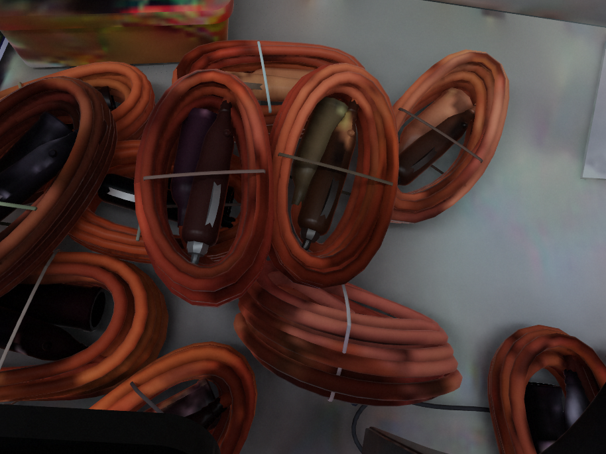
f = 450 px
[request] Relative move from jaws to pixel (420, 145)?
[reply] Right: 4.4 in, then up: 1.5 in, then forward: 7.7 in
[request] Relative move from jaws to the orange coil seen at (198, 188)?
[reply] Left: 1.3 in, then up: 1.4 in, then forward: 4.8 in
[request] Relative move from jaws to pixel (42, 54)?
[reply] Left: 6.9 in, then up: 3.8 in, then forward: 10.0 in
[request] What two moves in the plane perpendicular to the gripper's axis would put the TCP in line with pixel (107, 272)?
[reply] Left: 3.5 in, then down: 0.6 in
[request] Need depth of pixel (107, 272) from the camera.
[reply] 10.3 in
